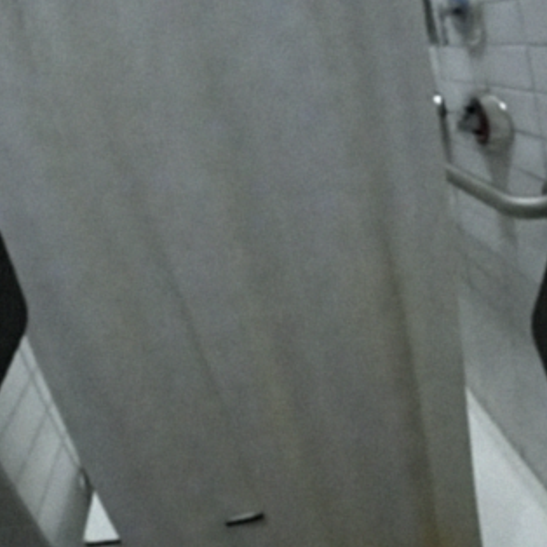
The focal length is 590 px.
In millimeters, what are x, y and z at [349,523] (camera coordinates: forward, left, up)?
(978, -123, -447)

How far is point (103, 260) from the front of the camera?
75.8 cm

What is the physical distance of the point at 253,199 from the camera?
2.504 feet

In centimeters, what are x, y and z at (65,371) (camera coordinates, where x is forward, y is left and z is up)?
(75.9, 27.7, -14.2)

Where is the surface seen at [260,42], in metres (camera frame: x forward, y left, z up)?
(0.657, 0.017, 0.271)

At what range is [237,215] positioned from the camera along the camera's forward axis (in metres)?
0.76

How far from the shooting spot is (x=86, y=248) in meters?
0.72

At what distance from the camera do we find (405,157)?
78.4cm

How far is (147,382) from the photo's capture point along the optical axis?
0.81 metres

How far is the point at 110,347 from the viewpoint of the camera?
750 millimetres

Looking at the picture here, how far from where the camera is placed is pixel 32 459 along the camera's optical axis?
931mm

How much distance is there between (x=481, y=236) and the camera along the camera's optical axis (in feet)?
4.07

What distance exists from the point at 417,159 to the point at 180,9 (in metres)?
0.37

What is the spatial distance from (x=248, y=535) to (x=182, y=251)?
0.54m
